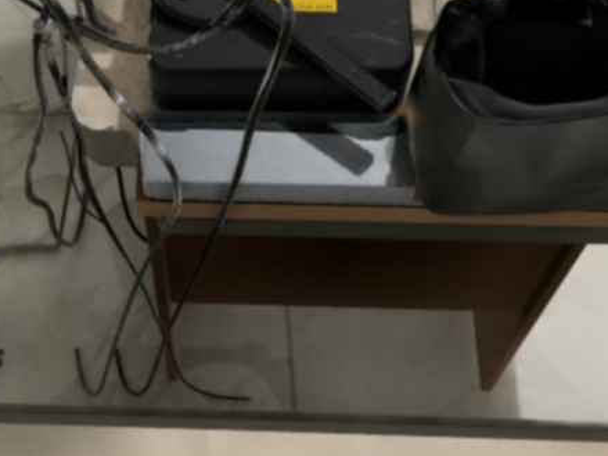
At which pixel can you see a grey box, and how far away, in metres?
(381,171), 1.197 metres

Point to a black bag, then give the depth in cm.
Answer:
[586,56], 117.2 cm

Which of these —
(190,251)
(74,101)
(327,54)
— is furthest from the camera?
(190,251)

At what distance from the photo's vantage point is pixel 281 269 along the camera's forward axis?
1524mm

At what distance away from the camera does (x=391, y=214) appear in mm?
1237

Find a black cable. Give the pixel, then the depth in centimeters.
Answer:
(285,35), 95.5 centimeters

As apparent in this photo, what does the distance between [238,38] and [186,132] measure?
0.12 meters

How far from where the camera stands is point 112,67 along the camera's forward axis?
4.205ft

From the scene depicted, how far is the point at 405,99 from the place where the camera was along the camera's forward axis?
50.62 inches

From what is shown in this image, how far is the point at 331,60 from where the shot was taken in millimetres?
1165

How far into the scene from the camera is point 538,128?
3.450 feet

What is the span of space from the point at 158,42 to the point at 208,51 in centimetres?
5.8

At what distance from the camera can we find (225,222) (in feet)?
4.13

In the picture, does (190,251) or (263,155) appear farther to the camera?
(190,251)

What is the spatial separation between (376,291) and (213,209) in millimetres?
438

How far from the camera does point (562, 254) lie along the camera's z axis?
144.8 centimetres

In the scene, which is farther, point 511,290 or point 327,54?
point 511,290

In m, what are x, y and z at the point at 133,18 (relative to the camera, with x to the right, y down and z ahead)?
(-0.213, -0.261, 1.316)

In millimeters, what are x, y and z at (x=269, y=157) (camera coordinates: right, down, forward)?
(-38, -78, 1195)

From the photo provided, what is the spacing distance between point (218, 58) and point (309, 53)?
0.10 meters
